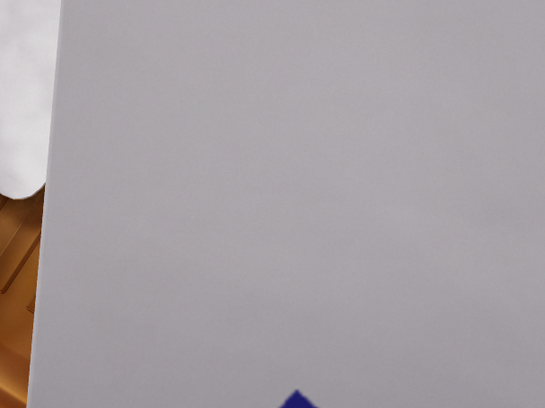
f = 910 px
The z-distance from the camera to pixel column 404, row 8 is 3.5 inches.
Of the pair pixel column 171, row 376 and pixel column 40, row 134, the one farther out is pixel column 40, row 134.
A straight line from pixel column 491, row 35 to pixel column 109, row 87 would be 1.5 inches long.
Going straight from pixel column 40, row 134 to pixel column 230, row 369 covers 4.1 inches.
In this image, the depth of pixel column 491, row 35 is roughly 3.5 inches.
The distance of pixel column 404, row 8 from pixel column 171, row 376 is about 1.6 inches.
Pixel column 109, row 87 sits 3.5 inches from the camera.
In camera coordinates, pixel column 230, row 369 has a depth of 3.3 inches.
